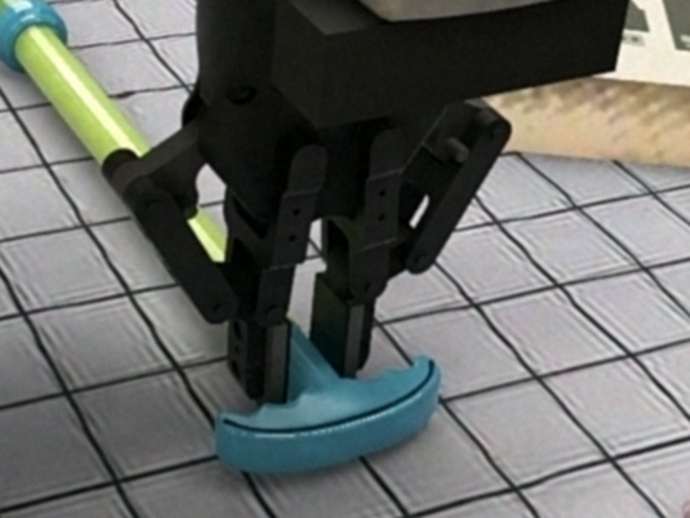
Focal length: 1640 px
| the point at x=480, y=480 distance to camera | 53 cm |
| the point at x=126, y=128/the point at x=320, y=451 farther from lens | the point at x=126, y=128 |
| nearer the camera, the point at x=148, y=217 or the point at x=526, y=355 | the point at x=148, y=217 |
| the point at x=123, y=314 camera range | 59 cm |
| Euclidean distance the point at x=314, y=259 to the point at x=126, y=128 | 9 cm |
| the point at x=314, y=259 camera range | 63 cm |
